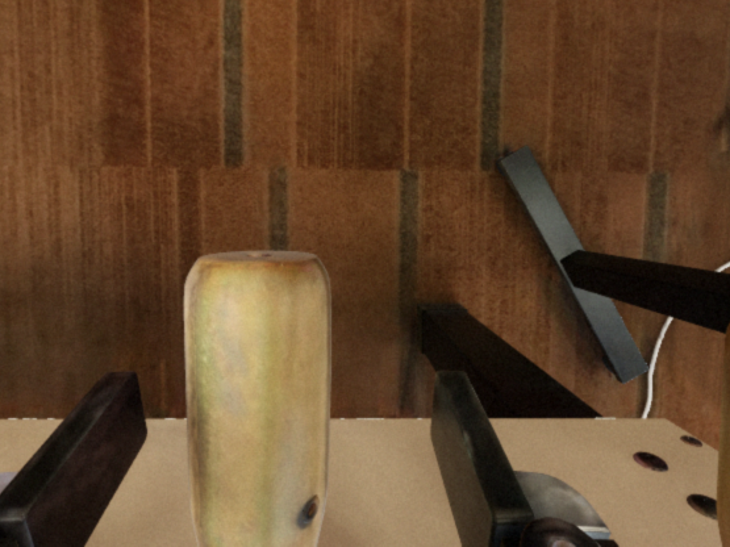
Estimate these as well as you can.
Operator: In which direction and by how much should the end effector translate sideways to align with the spot at pixel column 125, row 546, in millimeters? Number only. Positive means left.
Robot: 113
Operator: Estimate the left/right move needed to align the gripper with the spot at pixel column 666, row 454. Report lengths in millimeters. Number only. Count left as positive.
Robot: -287
Operator: How much distance separates the camera from the spot at pixel column 666, row 454, in millimeters? Number only.
Robot: 315
Operator: Is the spot at pixel column 451, row 537 less than 340 mm from where the fingers end?
Robot: Yes
Operator: if the hand moves 120 mm straight ahead, does it still fall short of the spot at pixel column 125, row 546
Robot: No
